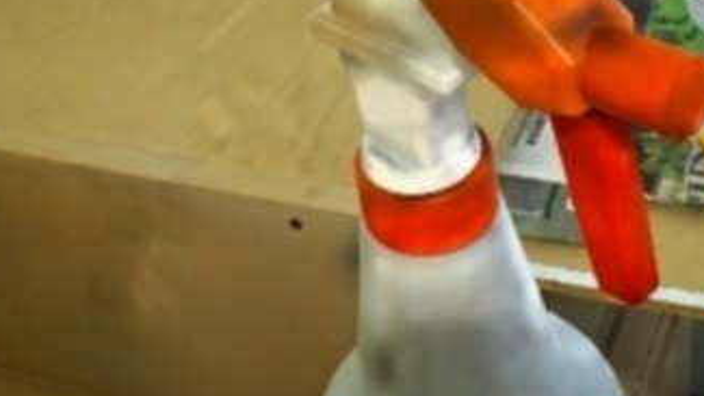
- nearest pick (the surface at (187, 327), the surface at (412, 159)): surface at (412, 159)
- distance from the surface at (507, 193) to the surface at (187, 327) (meters): 0.180
- the surface at (432, 282) or the surface at (137, 325) nearer camera: surface at (432, 282)
